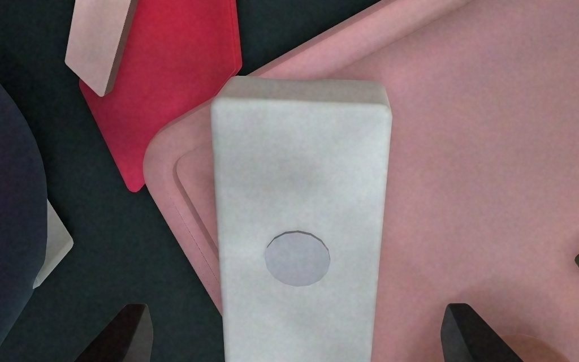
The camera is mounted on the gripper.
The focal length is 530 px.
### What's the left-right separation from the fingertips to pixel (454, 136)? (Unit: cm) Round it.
4cm to the right

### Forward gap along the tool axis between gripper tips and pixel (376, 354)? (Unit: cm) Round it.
approximately 3cm

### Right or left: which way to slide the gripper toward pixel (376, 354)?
right

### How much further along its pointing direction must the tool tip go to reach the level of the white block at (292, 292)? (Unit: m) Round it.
approximately 0.02m

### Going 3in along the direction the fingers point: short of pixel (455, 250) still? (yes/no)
no

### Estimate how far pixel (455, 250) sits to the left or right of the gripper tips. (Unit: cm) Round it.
5cm to the right

